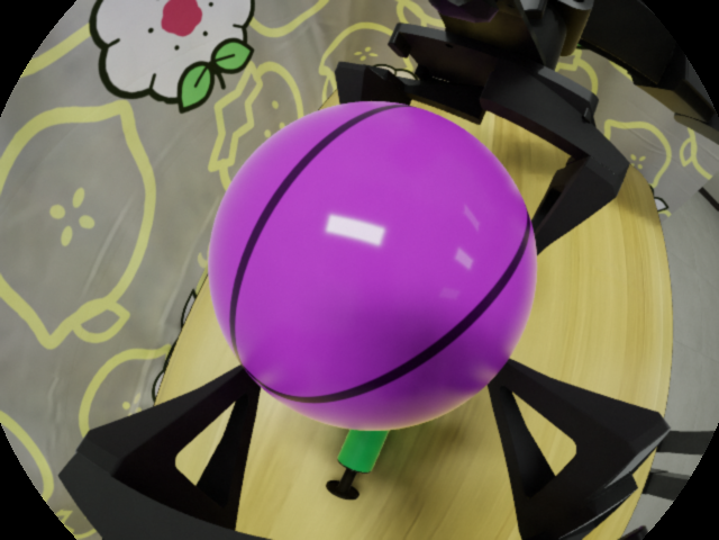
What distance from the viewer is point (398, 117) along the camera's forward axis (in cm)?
6.0

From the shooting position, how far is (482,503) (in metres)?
0.161

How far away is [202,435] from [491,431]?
280mm

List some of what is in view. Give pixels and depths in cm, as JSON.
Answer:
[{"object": "green hand pump", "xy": [357, 455], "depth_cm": 17.0}, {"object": "purple mini basketball", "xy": [344, 270], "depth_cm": 4.9}]

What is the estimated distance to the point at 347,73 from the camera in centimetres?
11.1

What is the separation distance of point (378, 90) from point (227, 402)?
0.528ft

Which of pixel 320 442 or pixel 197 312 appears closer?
pixel 320 442

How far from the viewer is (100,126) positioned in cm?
12.3

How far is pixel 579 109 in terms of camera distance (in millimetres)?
69

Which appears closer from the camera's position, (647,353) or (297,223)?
(297,223)

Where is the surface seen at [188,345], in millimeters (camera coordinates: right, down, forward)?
(-188, 83, 246)

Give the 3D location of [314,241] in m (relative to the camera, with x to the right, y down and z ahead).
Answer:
(-0.009, -0.005, 0.050)

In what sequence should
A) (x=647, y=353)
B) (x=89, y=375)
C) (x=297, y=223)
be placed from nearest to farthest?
(x=297, y=223) < (x=89, y=375) < (x=647, y=353)

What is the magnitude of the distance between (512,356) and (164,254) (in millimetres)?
360

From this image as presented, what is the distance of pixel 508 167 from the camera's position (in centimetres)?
29.5

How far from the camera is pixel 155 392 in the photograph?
257mm

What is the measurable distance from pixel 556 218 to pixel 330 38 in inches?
16.79

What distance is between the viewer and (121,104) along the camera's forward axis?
131mm
